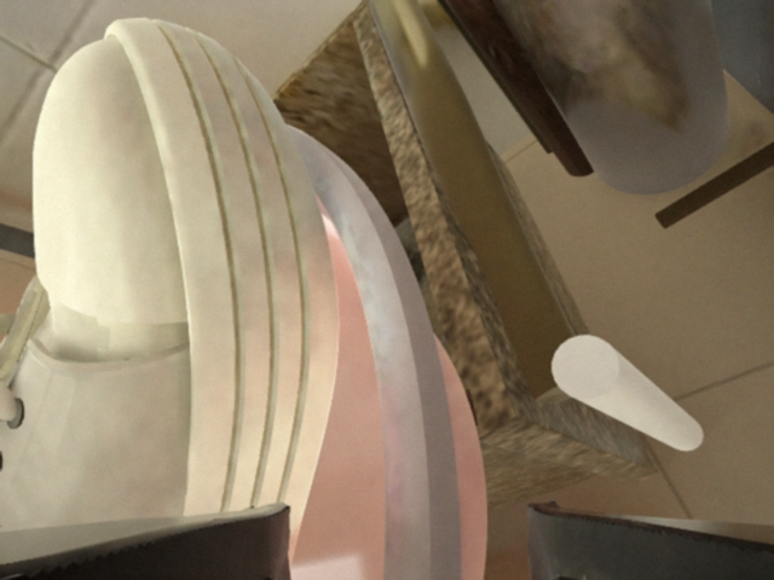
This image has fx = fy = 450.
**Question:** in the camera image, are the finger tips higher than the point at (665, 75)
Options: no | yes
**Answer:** no

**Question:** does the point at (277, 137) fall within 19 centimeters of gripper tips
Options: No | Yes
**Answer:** Yes

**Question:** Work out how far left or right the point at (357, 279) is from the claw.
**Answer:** 1.0 centimeters to the left

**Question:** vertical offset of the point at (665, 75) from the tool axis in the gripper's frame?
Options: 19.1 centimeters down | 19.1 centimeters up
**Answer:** 19.1 centimeters up

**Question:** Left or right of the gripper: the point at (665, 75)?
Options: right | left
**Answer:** right

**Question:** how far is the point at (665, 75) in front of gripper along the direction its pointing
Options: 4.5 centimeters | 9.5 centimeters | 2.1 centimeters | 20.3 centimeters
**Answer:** 20.3 centimeters

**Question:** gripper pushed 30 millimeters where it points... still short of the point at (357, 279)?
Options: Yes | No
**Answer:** No

